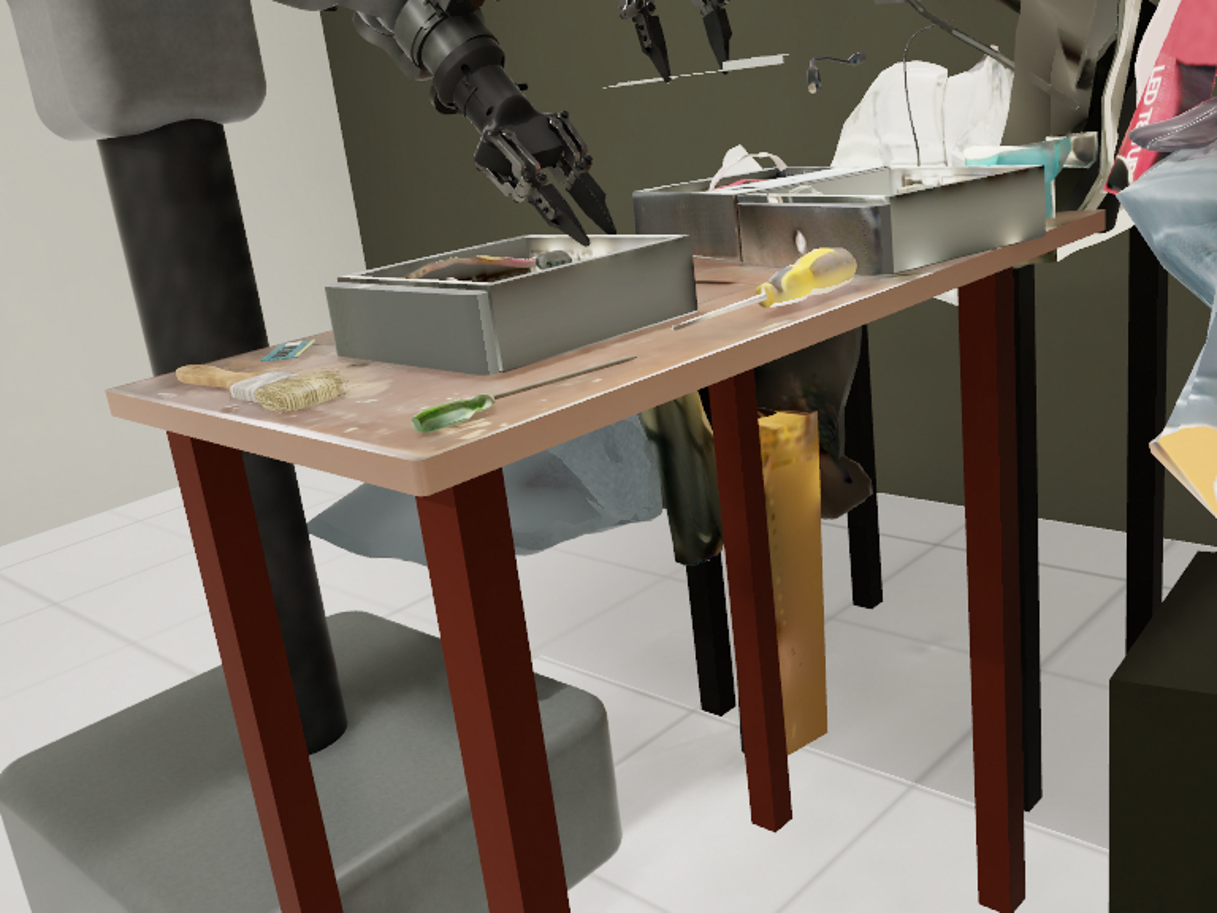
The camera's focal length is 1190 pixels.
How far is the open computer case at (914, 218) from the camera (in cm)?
105.5
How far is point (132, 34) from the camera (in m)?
1.153
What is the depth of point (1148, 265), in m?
1.673
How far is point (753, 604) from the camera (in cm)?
149.0
